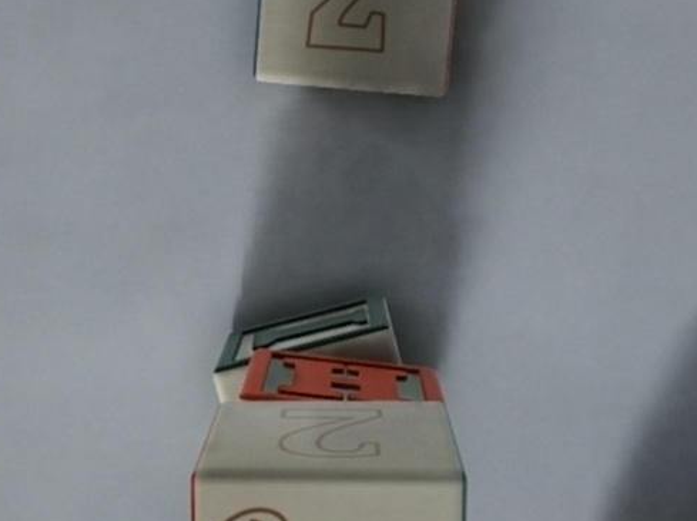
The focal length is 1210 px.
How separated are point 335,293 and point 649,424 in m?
0.064

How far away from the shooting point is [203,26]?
0.217 metres

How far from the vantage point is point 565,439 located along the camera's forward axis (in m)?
0.229

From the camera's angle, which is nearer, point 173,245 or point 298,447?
point 298,447

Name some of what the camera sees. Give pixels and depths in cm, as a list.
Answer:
- cube [362,26]: 18.7 cm

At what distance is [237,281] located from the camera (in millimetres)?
224

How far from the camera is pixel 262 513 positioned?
0.443 feet

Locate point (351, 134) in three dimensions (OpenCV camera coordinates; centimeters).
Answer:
(0.1, -2.3, 22.0)

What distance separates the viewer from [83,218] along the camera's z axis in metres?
0.222

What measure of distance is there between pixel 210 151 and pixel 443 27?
54 millimetres

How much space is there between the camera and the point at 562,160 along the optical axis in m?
0.221

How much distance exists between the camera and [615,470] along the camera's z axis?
0.754 ft

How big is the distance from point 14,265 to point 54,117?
2.8 cm

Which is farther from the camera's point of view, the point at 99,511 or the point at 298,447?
the point at 99,511

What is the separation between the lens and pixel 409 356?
0.743 ft

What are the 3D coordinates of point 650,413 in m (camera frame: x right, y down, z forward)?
(0.057, 0.029, 0.228)

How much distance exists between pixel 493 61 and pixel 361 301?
4.9 cm
